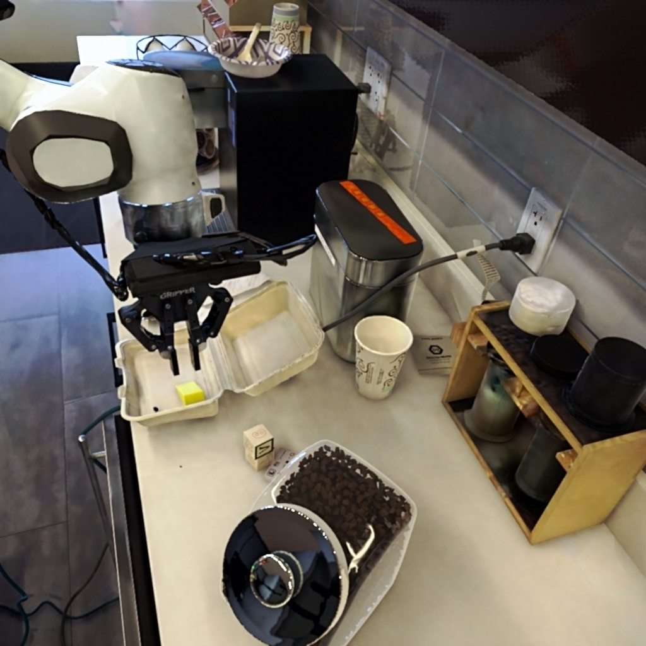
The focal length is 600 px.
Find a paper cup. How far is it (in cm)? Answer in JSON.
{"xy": [384, 337], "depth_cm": 96.2}
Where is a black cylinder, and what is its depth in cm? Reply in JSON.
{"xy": [618, 376], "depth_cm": 64.6}
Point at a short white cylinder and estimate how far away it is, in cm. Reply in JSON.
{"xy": [536, 301], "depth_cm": 79.5}
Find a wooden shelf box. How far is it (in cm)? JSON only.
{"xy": [615, 461], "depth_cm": 69.7}
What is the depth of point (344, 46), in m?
1.447
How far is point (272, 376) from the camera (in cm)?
85.0
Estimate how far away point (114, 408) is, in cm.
90.8
